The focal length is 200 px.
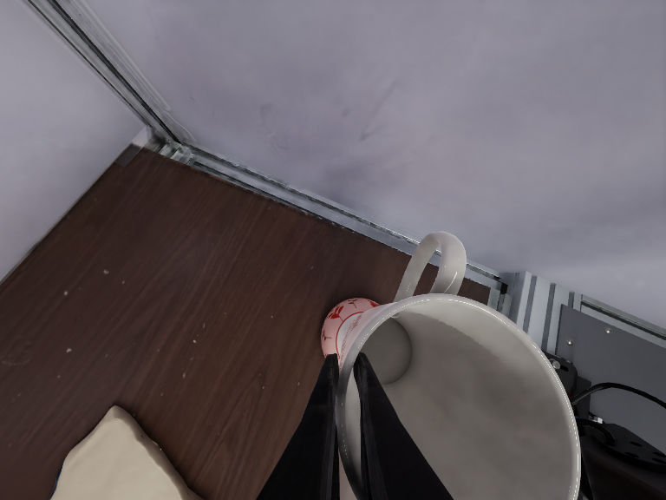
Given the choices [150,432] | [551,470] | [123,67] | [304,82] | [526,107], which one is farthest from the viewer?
[123,67]

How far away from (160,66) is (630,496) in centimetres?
64.7

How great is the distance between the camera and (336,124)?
0.238 metres

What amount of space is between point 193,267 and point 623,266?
57.3cm

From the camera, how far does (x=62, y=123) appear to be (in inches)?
11.80

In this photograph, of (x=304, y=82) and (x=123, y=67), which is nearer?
(x=304, y=82)

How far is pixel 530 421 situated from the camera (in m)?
0.088

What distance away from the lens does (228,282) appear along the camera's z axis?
0.312 meters

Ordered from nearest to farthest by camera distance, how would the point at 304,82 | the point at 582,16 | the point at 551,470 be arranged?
the point at 551,470 → the point at 582,16 → the point at 304,82

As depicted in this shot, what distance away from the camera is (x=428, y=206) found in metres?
0.294

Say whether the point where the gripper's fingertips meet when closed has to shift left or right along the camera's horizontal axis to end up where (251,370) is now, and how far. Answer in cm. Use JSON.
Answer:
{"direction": "left", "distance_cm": 11.9}

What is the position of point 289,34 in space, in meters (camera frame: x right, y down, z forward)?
(-0.039, -0.190, 0.176)

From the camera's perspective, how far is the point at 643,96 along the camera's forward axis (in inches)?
4.81

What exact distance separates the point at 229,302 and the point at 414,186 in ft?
1.040

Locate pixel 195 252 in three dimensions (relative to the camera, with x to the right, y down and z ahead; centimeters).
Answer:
(-22.3, 0.4, 32.5)

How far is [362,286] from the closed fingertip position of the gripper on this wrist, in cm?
22.6

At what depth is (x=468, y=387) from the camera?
12.5 cm

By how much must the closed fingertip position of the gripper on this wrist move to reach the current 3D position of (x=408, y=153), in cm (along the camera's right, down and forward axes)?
(8.0, -16.3, 13.8)

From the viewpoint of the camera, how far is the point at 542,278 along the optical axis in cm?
32.4

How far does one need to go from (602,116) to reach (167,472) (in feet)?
1.719

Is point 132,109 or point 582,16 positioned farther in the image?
point 132,109

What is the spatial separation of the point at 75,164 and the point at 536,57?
0.590 m

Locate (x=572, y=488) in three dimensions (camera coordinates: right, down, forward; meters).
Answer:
(0.084, 0.084, 0.070)

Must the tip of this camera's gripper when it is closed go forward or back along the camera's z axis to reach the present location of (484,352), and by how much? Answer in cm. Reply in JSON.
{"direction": "forward", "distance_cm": 1.8}

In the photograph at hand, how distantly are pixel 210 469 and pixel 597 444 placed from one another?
405 millimetres

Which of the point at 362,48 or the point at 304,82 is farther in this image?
the point at 304,82

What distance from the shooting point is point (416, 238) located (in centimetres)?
38.5
